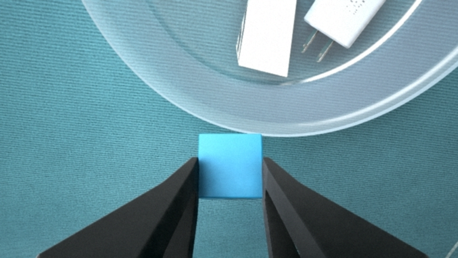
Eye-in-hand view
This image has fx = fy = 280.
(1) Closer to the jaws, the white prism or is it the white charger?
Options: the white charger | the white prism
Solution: the white prism
